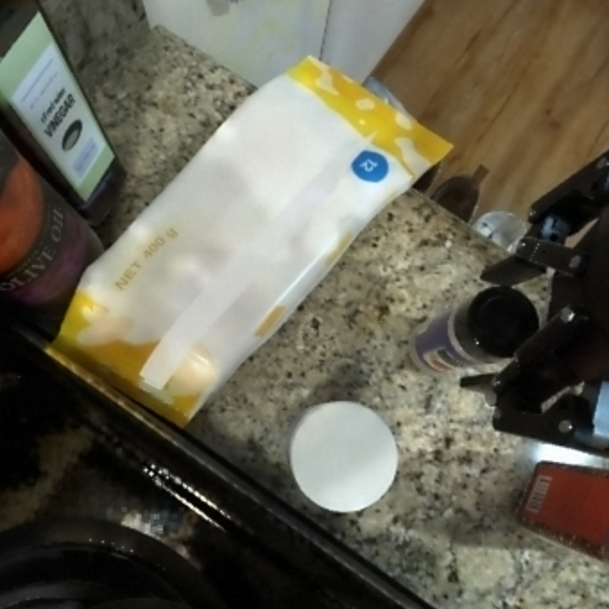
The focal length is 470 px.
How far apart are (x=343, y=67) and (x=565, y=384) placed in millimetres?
1028

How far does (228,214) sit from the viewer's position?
341mm

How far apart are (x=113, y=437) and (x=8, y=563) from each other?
10.3cm

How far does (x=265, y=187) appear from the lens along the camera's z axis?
35.0 centimetres

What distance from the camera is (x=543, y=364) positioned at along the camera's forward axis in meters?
0.24

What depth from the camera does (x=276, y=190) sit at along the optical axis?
0.35 m

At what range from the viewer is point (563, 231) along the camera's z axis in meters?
0.28

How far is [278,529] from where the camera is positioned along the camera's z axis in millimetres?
290

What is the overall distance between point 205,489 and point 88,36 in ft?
1.15

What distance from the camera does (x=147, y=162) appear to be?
405 millimetres

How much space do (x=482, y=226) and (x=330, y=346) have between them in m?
0.55

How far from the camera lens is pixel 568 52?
60.74 inches

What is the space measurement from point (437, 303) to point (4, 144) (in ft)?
1.05

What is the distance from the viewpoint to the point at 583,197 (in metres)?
0.26

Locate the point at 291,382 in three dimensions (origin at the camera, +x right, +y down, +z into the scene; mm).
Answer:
(-13, 65, 374)

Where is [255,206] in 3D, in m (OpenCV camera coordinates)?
(-0.037, -0.068, 0.345)

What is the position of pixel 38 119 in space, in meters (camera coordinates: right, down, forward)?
(-0.150, -0.102, 0.264)

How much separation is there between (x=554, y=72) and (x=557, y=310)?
5.173ft
